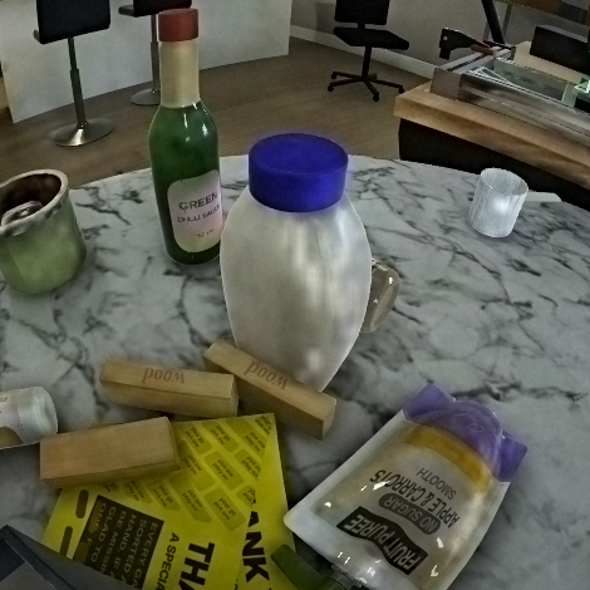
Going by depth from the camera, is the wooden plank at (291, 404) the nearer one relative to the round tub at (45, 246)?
Yep
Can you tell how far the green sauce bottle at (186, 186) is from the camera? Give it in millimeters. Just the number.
259
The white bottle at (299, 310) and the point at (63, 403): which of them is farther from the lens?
point at (63, 403)
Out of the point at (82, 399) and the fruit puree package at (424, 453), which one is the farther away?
point at (82, 399)
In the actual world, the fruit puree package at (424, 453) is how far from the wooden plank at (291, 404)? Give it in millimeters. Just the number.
68
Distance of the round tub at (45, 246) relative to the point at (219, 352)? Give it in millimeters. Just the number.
154
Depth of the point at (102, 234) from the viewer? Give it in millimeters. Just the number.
334
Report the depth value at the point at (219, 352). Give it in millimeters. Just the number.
225
